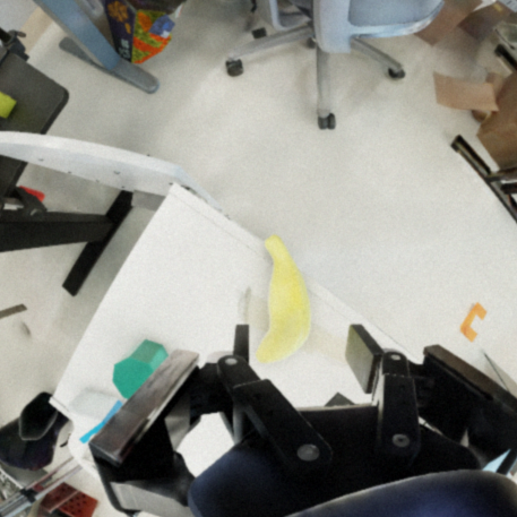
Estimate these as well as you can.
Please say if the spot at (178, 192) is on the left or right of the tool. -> left
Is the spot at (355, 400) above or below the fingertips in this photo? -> below
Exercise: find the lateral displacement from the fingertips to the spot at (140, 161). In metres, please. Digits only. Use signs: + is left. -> 0.105
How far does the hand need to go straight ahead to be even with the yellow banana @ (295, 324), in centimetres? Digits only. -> 4.2
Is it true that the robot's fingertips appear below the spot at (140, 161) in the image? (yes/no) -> yes
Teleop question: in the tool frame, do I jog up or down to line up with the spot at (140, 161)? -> up
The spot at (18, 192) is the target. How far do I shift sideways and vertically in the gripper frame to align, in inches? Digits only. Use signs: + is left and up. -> 14.6, 3.7
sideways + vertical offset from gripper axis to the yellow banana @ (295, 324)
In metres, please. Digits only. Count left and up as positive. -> -0.006, -0.012
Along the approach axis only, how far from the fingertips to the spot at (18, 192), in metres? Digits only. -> 0.230
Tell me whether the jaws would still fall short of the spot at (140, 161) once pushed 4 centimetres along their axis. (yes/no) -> yes
